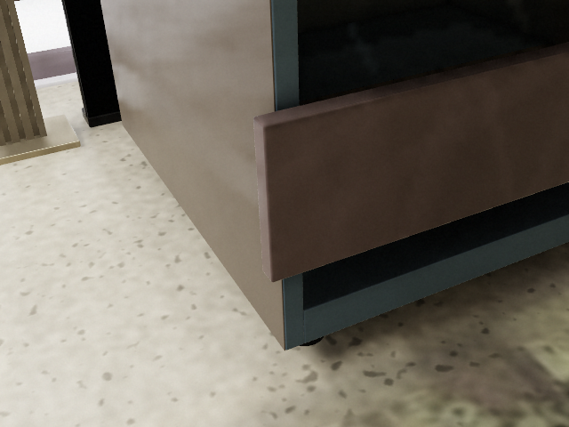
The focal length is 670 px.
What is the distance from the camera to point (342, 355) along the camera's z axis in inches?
26.24

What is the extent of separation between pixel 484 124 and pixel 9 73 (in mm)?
752

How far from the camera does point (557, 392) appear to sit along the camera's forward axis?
2.027ft

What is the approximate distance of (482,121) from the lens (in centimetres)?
55.2

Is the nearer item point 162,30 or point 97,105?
point 162,30

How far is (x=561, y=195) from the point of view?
0.742m

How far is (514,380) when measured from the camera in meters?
0.632

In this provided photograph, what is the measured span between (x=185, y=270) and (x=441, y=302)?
29.6 cm

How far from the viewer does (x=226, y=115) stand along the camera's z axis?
57.7 centimetres

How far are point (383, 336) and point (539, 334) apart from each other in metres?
0.159

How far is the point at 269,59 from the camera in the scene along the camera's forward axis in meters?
0.462

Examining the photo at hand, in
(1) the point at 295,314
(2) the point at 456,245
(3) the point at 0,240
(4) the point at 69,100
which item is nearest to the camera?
(1) the point at 295,314

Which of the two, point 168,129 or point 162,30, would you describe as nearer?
point 162,30

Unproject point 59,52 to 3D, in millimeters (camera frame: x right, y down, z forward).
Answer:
(-436, -311, 1293)

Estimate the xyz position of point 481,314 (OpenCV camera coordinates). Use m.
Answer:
(0.210, 0.107, 0.711)

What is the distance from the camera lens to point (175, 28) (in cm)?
64.1

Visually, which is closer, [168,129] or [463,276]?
[463,276]

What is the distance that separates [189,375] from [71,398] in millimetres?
112

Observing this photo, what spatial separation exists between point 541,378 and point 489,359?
0.164ft

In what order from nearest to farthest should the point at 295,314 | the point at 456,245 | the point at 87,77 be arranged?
the point at 295,314 < the point at 456,245 < the point at 87,77

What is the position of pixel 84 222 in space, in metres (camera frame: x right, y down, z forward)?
(-0.264, 0.012, 0.884)

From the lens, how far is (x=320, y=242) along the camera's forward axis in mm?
534

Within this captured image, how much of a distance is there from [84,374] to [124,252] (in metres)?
0.204
